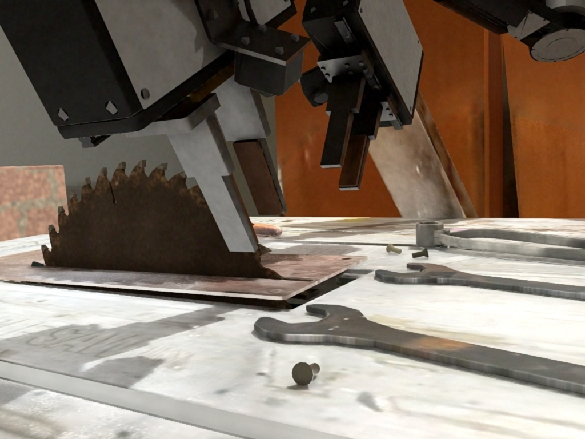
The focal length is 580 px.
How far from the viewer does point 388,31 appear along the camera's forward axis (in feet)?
1.531

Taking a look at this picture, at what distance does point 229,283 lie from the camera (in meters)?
0.348

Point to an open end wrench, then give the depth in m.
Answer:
(440, 275), 0.356 m

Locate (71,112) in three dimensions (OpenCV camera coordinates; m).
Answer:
(-0.084, -0.041, 0.220)

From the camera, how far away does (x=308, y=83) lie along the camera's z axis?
48.3cm

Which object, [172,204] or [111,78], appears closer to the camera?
[111,78]

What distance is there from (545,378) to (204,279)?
22.4 centimetres

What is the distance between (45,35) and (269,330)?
0.147 metres

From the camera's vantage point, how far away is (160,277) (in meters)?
0.382

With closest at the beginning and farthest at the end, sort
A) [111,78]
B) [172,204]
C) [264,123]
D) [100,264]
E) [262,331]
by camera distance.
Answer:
[111,78], [262,331], [264,123], [172,204], [100,264]

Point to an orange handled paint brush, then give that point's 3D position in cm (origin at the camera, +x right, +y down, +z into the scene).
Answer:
[273, 229], at (-2.1, 1.1, 62.3)

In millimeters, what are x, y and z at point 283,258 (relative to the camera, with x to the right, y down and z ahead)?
(-7, 28, 424)

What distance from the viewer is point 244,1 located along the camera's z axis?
257 mm

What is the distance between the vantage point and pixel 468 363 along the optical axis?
0.206 metres

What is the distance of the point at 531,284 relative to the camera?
32.1 cm

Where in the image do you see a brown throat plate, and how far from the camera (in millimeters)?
(298, 284), 329 millimeters

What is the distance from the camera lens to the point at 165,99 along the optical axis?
22.1 centimetres

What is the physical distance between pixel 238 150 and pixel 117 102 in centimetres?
10.7

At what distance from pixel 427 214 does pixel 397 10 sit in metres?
0.337

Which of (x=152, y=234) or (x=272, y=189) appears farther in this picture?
(x=152, y=234)

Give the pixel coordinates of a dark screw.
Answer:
[303,373]
